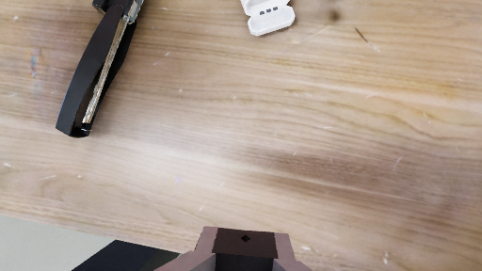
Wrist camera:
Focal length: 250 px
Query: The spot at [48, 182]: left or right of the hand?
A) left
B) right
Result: A)
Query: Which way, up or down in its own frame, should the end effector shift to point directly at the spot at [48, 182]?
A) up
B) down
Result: B)
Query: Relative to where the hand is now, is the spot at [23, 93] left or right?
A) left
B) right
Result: A)
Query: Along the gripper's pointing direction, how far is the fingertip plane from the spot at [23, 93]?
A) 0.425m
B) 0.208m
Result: B)
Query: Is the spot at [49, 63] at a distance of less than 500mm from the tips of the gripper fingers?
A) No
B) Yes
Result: B)
